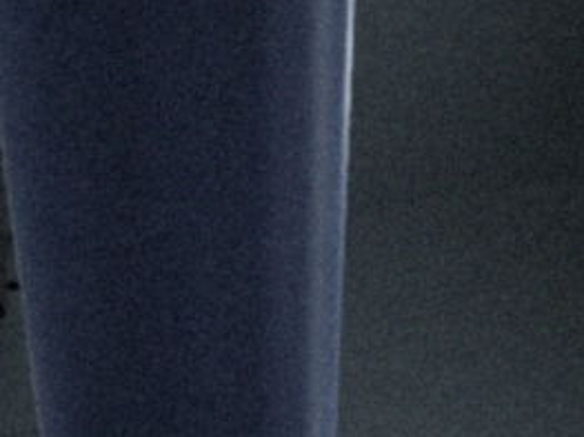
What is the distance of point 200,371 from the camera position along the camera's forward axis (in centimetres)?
2.7

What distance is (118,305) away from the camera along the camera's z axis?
0.026 metres

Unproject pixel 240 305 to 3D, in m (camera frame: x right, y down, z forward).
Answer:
(-0.001, 0.002, 0.026)

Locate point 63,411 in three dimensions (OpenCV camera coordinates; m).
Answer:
(-0.005, 0.004, 0.028)

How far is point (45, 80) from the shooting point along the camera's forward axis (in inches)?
0.92

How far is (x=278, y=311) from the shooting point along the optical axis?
0.088 feet

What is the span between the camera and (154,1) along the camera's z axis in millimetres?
22

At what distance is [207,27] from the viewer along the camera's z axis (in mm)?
23

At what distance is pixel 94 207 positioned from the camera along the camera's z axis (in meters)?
0.025

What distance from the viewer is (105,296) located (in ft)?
0.085

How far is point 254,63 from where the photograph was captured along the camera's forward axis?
0.92 inches

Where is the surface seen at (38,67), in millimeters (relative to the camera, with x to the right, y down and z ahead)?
(-4, -3, 23)
